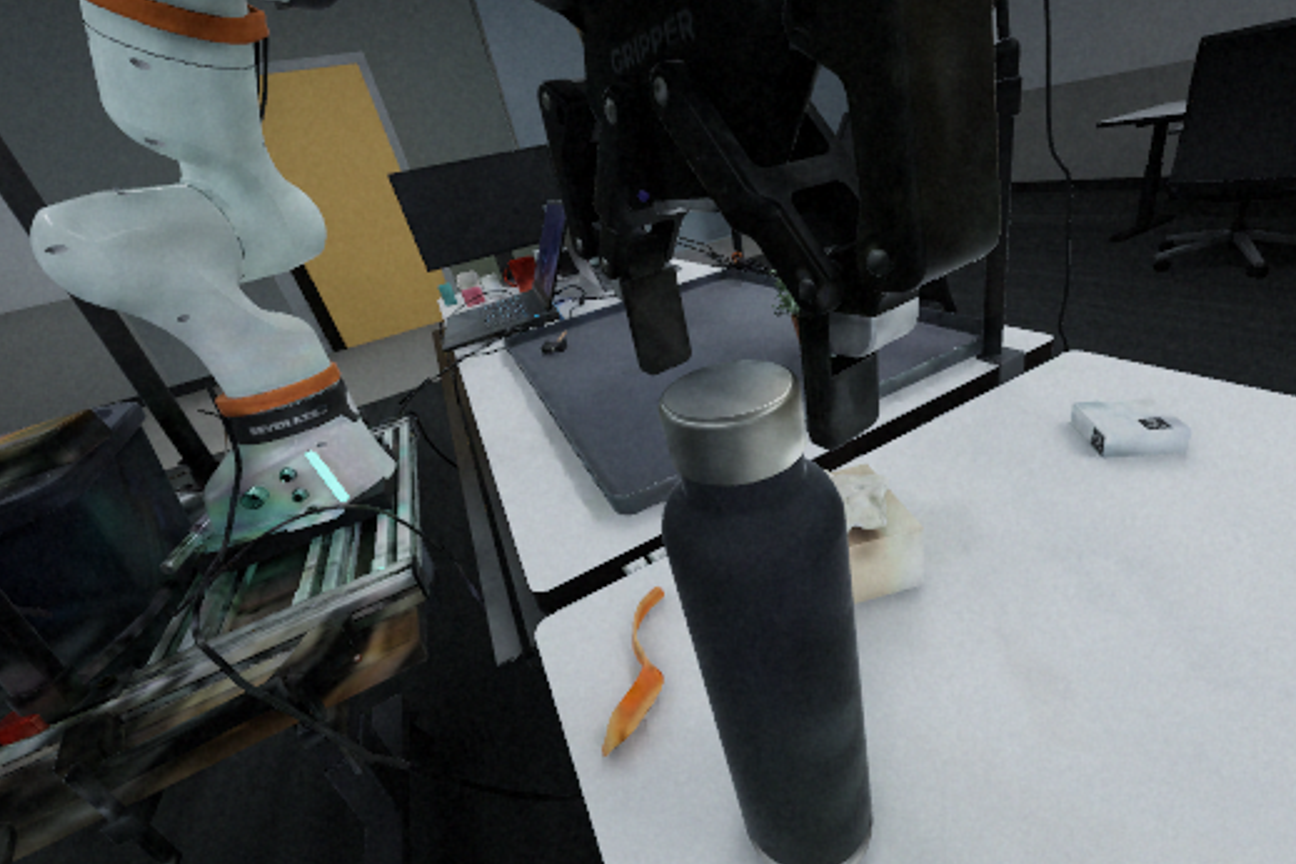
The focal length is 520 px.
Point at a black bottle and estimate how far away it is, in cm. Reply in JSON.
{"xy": [742, 620], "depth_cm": 18.3}
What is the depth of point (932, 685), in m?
0.347
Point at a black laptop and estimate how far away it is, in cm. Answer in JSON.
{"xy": [530, 310], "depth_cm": 140.0}
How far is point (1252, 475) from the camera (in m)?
0.457
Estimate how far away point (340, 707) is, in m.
0.511
